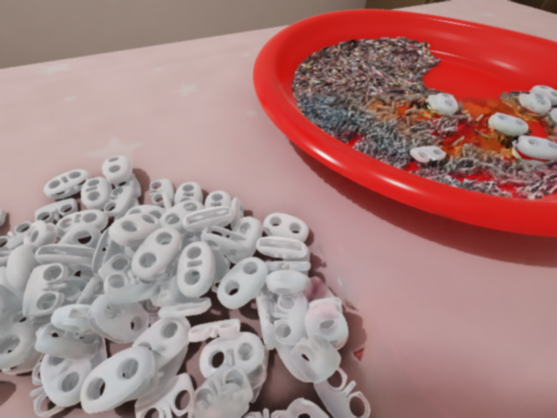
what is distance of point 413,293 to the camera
10.9 cm
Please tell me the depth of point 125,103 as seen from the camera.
19.9 cm
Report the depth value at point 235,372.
8.4 cm
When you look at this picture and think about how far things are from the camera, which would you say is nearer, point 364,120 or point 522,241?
point 522,241
